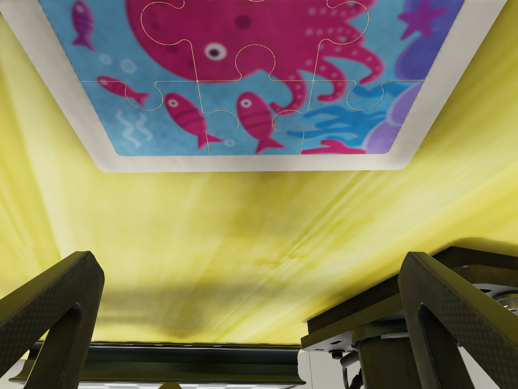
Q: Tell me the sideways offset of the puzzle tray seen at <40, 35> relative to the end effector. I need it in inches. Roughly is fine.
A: left by 2 in
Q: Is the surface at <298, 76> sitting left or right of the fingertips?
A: right
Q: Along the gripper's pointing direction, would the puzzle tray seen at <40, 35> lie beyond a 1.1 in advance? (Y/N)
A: N
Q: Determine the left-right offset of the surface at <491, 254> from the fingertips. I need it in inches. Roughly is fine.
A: right by 6 in
